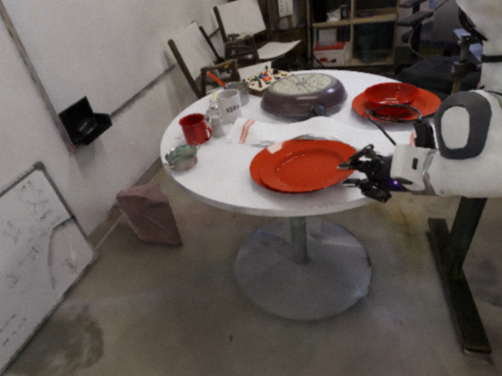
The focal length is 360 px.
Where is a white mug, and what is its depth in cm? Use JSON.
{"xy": [227, 107], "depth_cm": 123.9}
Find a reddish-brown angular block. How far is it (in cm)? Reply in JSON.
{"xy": [145, 219], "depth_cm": 180.4}
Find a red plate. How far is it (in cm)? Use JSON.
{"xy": [316, 164], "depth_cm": 95.6}
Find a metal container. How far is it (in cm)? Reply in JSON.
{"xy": [179, 159], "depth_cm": 113.8}
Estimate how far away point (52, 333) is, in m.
1.577
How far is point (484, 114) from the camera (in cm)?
55.1
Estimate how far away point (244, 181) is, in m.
0.986
